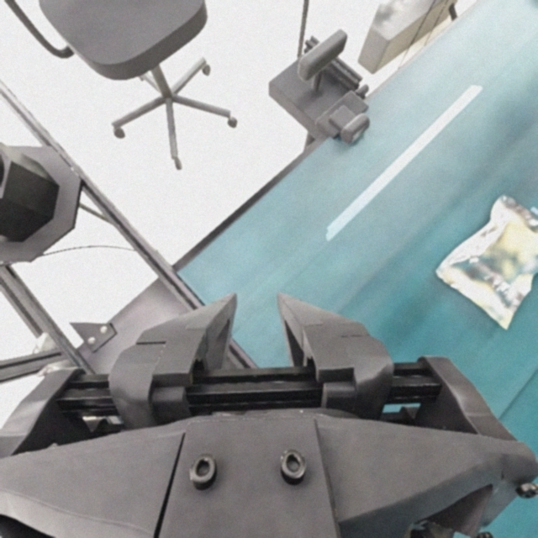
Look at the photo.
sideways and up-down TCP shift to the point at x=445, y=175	right by 12.3in, up by 2.6in
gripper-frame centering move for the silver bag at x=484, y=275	right by 13.2in, down by 2.6in
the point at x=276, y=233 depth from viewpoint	13.9in
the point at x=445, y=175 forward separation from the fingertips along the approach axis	10.0in
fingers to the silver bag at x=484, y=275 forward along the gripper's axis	5.7in
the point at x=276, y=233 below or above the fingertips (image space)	above
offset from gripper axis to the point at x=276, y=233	right by 1.2in, down by 0.6in
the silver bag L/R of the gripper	right
